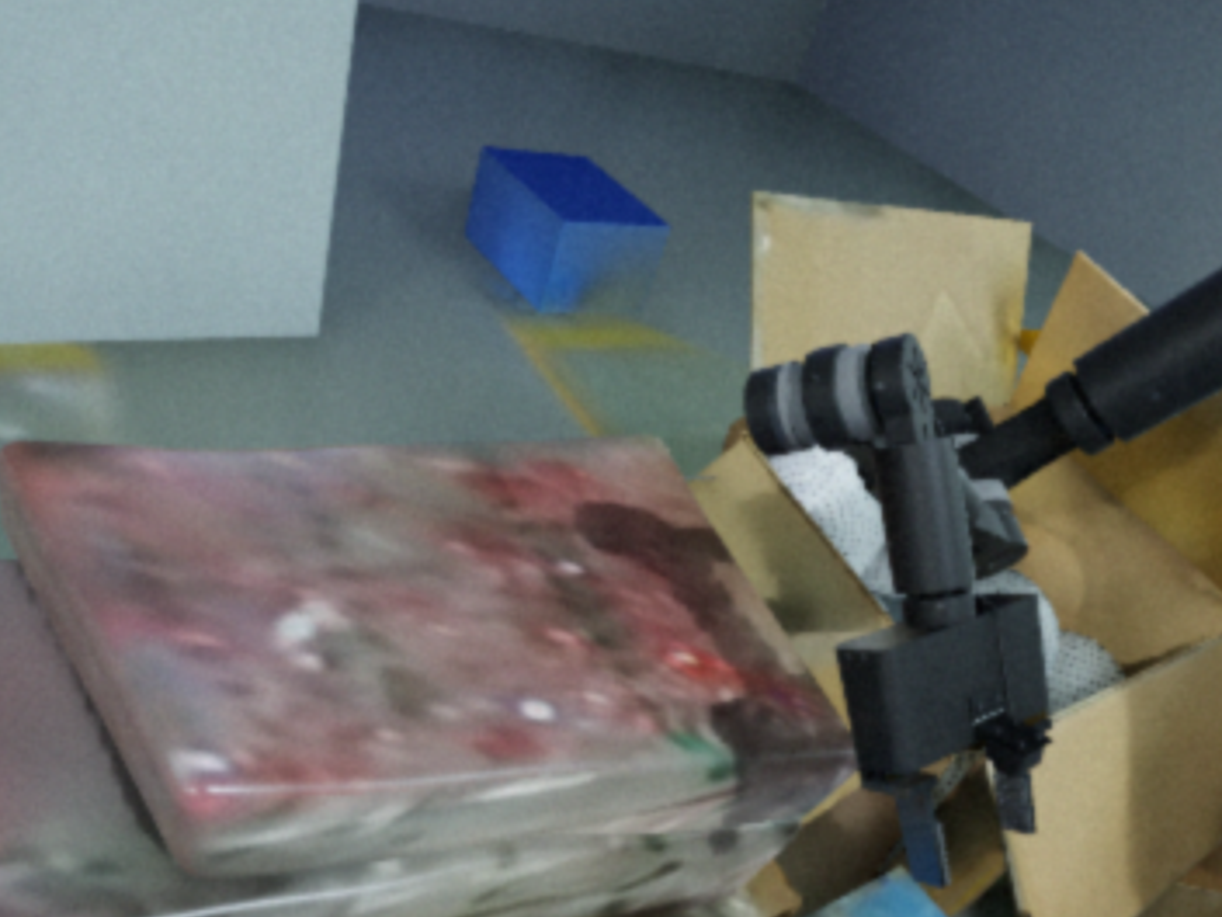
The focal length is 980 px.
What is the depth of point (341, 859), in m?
0.584
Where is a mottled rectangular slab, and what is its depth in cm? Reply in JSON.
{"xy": [234, 661], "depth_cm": 58.2}
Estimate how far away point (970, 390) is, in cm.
144.4
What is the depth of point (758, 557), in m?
1.103
